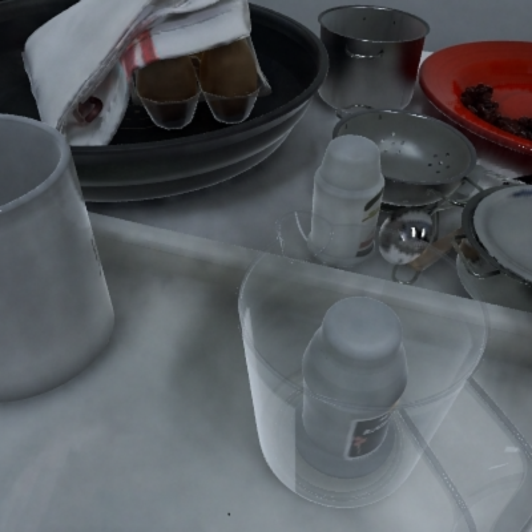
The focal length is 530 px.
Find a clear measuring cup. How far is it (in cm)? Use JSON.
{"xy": [297, 446], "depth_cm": 17.1}
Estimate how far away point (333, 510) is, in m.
0.20
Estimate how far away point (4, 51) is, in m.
0.46
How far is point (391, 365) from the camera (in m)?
0.18
